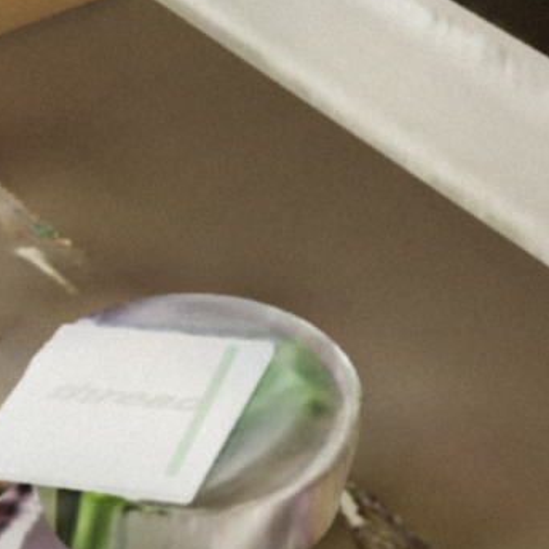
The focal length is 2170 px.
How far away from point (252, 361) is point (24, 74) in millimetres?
187

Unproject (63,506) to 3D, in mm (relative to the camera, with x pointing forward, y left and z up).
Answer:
(483, 47, -52)

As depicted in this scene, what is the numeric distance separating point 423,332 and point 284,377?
64mm

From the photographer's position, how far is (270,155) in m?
0.628

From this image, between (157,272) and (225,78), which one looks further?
(225,78)

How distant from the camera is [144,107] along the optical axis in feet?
2.124

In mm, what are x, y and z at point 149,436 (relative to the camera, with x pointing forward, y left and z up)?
(485, 28, -36)

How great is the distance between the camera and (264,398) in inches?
19.86

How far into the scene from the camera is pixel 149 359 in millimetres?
508

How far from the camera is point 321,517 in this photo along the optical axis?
1.613 feet

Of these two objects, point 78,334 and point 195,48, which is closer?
point 78,334

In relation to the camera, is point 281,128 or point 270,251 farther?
point 281,128

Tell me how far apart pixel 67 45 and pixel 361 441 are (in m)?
0.204

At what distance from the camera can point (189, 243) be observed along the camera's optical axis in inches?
23.33

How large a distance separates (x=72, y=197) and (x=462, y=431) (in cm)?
14.2

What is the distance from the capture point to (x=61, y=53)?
0.672 metres

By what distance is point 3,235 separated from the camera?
1.950 ft
